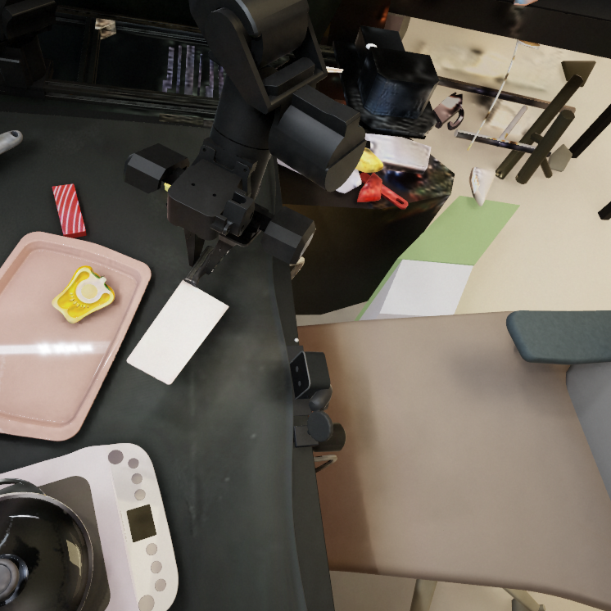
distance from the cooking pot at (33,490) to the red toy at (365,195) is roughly 84.3 centimeters
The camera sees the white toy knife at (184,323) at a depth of 48.8 centimeters.
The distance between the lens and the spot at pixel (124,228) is 60.0 centimeters.
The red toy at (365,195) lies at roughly 104.2 centimeters from the camera.
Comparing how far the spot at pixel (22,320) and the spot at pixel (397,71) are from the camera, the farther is the spot at pixel (397,71).
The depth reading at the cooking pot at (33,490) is 37.3 centimeters.
